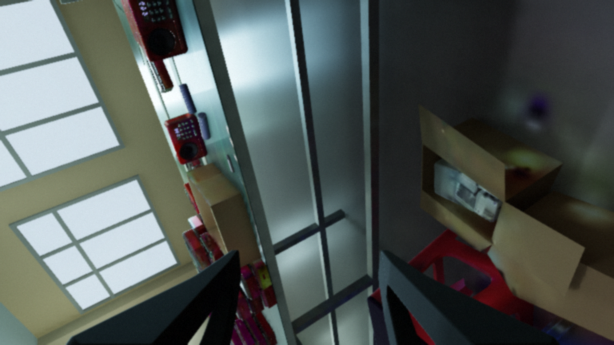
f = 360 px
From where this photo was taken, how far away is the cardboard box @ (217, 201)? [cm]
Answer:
Roughly 74.1 cm
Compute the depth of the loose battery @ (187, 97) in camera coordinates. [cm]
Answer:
Roughly 79.5 cm
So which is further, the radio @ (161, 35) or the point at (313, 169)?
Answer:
The point at (313, 169)
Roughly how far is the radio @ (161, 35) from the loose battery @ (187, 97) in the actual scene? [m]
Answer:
Roughly 0.188 m
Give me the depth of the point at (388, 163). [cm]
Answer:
Roughly 156.1 cm
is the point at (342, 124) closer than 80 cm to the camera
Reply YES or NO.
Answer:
NO
